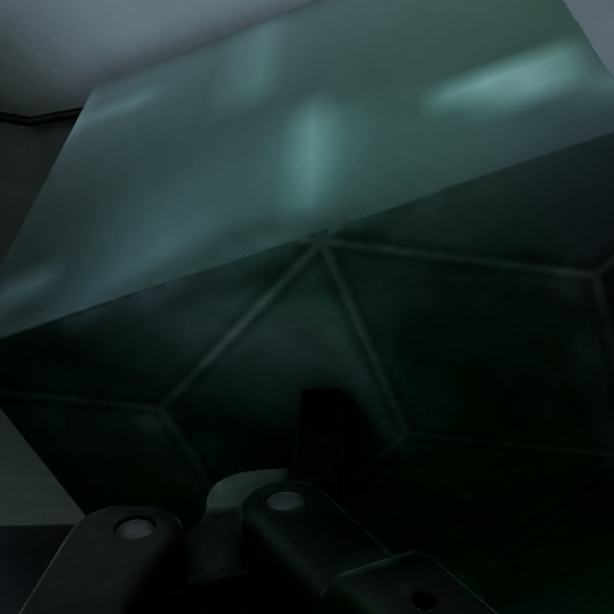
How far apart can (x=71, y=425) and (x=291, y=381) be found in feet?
0.130

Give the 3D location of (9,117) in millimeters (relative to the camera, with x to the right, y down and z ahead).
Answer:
(-79, -50, 242)

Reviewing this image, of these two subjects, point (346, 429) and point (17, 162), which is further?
point (17, 162)

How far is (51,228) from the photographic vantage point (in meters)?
0.175

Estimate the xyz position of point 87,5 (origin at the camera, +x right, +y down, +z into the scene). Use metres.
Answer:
(-0.055, -0.076, 0.229)

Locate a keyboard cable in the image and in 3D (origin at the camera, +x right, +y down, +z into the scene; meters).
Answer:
[64,116], at (-0.065, -0.051, 0.242)

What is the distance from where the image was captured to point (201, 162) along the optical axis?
173 millimetres

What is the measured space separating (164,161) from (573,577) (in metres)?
0.117

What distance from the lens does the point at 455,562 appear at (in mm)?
182

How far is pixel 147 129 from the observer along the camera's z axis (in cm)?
19.7

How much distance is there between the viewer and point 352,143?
0.507 ft

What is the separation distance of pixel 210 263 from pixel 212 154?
4.0cm

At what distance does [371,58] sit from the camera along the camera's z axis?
0.181 metres

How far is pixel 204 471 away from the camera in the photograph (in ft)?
0.546

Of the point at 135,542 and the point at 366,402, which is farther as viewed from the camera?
the point at 366,402

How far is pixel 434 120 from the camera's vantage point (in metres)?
0.150

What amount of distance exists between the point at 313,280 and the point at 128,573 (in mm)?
56
